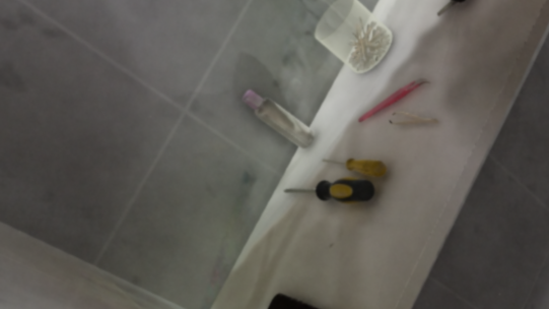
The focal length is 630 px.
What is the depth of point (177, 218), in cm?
83.0
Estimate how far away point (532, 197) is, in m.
1.225
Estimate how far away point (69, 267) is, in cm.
63.9
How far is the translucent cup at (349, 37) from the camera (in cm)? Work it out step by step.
True size: about 7.2 cm
Edges: (334, 54), (372, 14)
Size in the image = sqrt((372 - 334)^2 + (54 - 14)^2) = 55 px
Distance = focal length * true size / size in the image = 630 * 7.2 / 55 = 82.5 cm
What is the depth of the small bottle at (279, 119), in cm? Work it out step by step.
True size: about 9.1 cm
Edges: (259, 105), (311, 142)
Size in the image = sqrt((311 - 259)^2 + (142 - 105)^2) = 64 px
Distance = focal length * true size / size in the image = 630 * 9.1 / 64 = 89.6 cm
